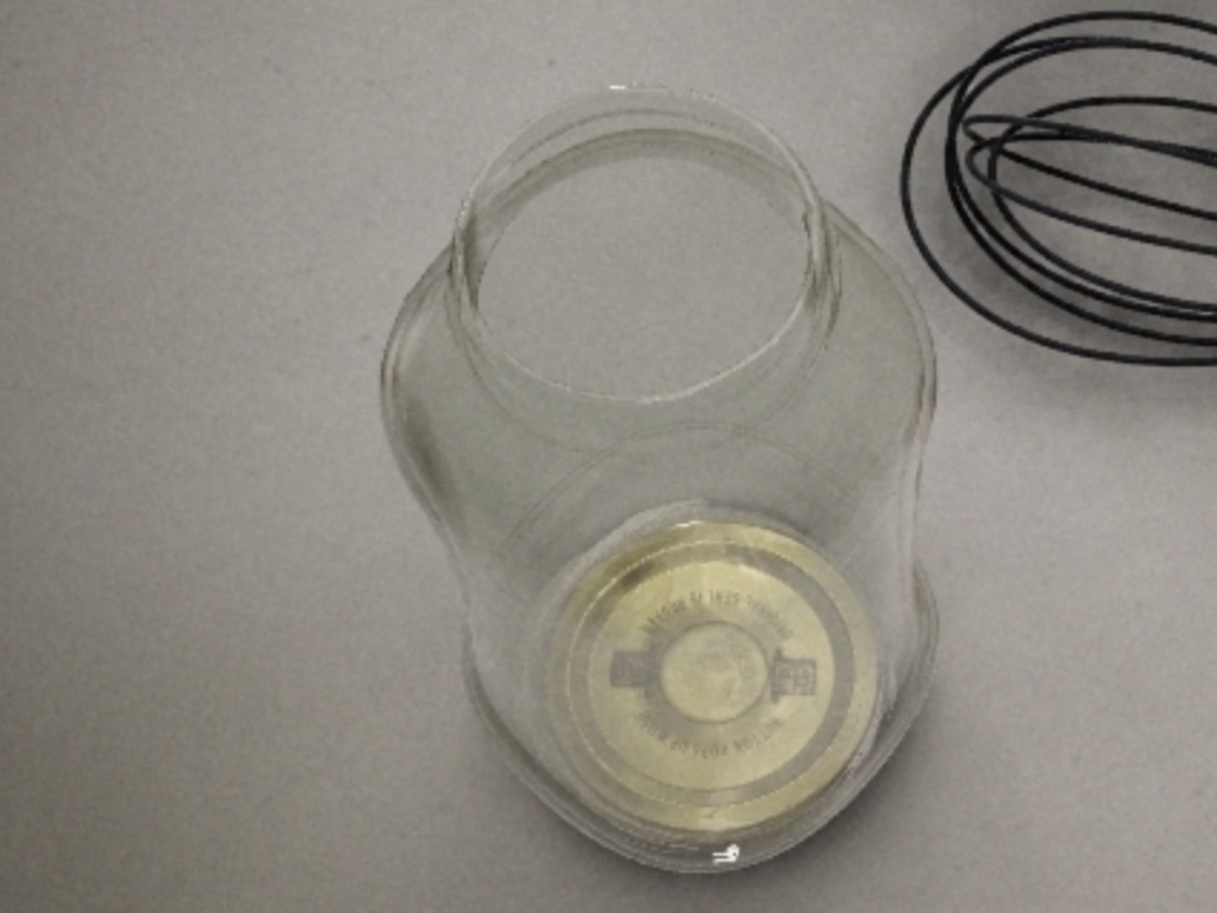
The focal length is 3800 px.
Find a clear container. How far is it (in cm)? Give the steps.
Location: (708, 685)
Edges: (441, 548), (936, 396)
Span in the image = √((936 − 441)² + (548 − 396)²) = 518 px
True span ≈ 8.3 cm
Distance = focal length × true span / span in the image = 3800 × 8.3 / 518 = 60.9 cm
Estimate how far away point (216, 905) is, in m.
0.72
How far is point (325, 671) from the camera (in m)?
0.74
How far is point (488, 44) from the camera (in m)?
0.81
